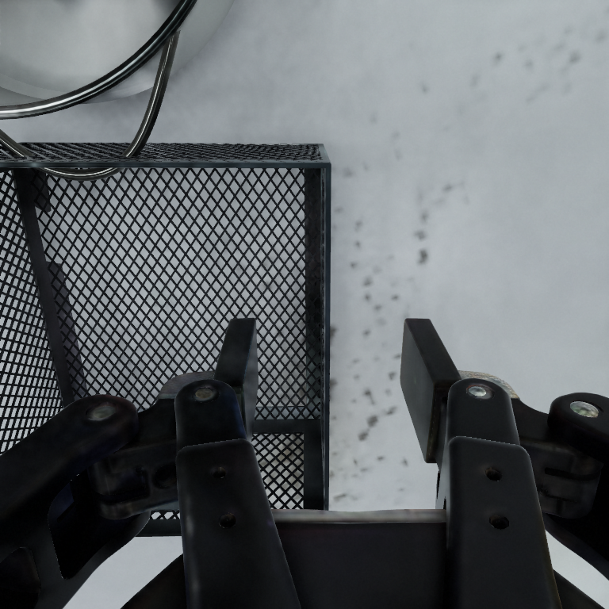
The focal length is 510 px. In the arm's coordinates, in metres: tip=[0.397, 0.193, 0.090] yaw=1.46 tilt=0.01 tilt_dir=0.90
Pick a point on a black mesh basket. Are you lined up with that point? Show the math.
Black mesh basket: pixel (319, 290)
Where the gripper would land: (324, 293)
Error right in the picture ≈ -0.002 m
Error up in the picture ≈ 0.001 m
Picture right, in the arm's axes = (cos(yaw), sin(yaw)) = (cos(1.46), sin(1.46)) = (0.111, 0.994)
Picture up, in the arm's axes = (-sin(yaw), cos(yaw)) = (-0.994, 0.111)
Move = error right · picture right + error up · picture up = -0.002 · (0.111, 0.994) + 0.001 · (-0.994, 0.111) = (-0.001, -0.002) m
New position = tip + move = (0.397, 0.193) + (-0.001, -0.002) = (0.396, 0.191) m
Length of the move = √((-0.001)² + (-0.002)²) = 0.002 m
Lined up (within 0.02 m)? 0.002 < 0.02, so yes
